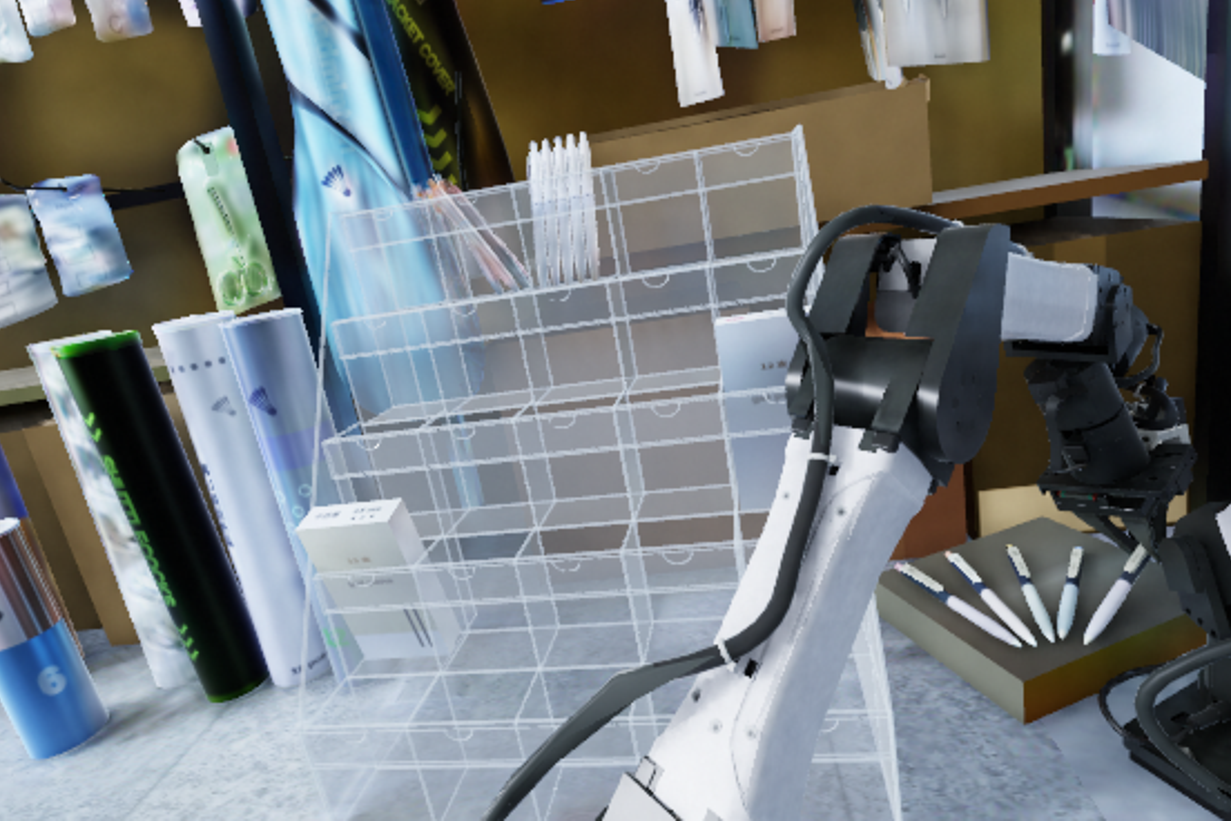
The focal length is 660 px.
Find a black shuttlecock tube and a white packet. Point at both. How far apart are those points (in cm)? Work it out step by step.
Black shuttlecock tube: pixel (143, 480), depth ≈ 63.0 cm
White packet: pixel (944, 18), depth ≈ 72.6 cm
Offset in the image plane ≈ 94.9 cm
Depth offset = 72.6 - 63.0 = 9.6 cm
Straight-line distance = √(offset in the image plane² + depth offset²) = √(94.9² + 9.6²) = 95.4 cm
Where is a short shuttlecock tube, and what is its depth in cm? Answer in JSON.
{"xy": [63, 694], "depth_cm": 65.7}
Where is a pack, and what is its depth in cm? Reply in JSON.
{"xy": [1, 12], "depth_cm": 78.5}
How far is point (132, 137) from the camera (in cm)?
99.9
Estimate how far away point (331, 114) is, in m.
0.667
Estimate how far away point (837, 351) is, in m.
0.363
